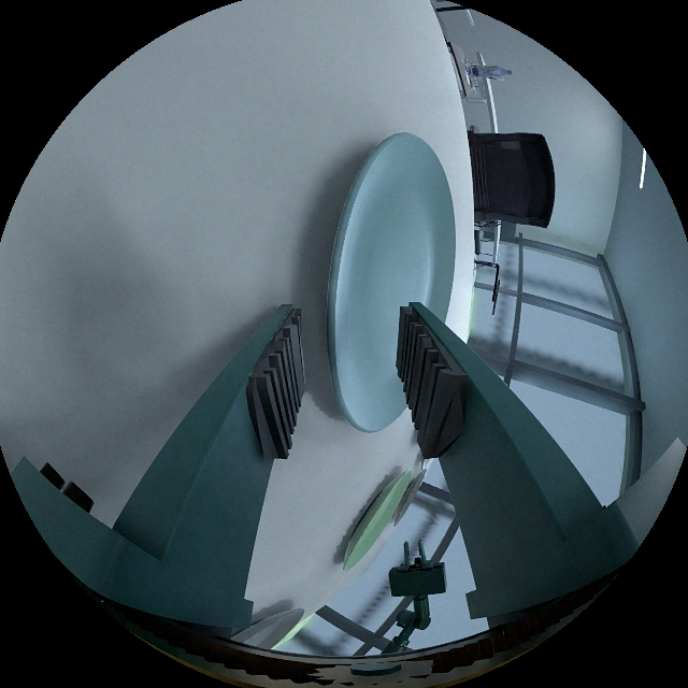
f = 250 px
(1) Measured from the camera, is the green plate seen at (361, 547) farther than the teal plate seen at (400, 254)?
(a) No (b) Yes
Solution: b
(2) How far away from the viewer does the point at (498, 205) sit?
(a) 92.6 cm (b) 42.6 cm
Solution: a
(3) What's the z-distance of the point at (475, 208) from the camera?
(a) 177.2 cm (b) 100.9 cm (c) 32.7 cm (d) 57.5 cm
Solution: b
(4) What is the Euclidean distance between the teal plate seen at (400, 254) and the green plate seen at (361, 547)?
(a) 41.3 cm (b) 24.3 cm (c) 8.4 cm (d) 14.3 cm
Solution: a
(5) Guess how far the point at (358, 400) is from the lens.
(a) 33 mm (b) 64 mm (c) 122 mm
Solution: c
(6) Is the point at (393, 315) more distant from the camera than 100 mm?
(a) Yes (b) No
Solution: a
